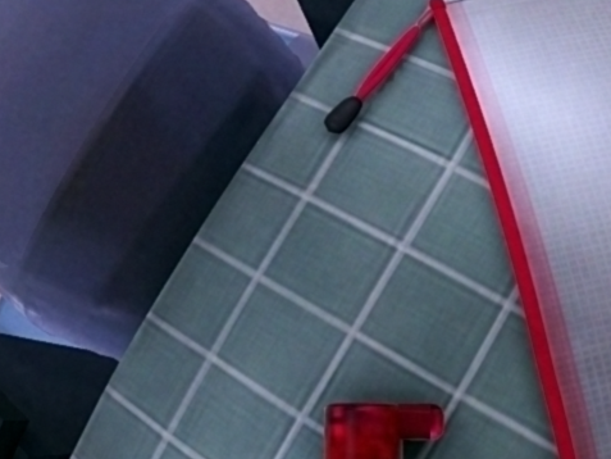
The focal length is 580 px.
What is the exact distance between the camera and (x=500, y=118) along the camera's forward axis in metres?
0.23

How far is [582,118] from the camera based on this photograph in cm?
21.9

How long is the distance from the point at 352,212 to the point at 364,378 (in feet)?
0.22

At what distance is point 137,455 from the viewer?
0.763ft

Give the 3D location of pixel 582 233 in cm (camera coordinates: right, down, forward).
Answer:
(10.6, -0.1, 20.6)

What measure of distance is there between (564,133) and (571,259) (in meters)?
0.05

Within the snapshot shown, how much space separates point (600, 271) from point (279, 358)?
0.13 metres

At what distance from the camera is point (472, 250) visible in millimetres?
219

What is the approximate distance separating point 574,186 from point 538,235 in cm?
2.6

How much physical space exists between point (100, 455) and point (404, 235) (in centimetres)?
16.6

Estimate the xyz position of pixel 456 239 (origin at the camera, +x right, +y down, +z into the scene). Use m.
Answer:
(0.059, 0.003, 0.222)

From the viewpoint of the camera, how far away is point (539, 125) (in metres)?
0.22

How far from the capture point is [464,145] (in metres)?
0.23

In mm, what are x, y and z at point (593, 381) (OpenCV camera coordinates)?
(106, 54, 189)

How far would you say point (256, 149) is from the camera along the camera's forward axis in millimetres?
259

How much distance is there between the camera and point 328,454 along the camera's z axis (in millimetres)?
188

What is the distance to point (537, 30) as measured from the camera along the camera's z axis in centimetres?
23.8
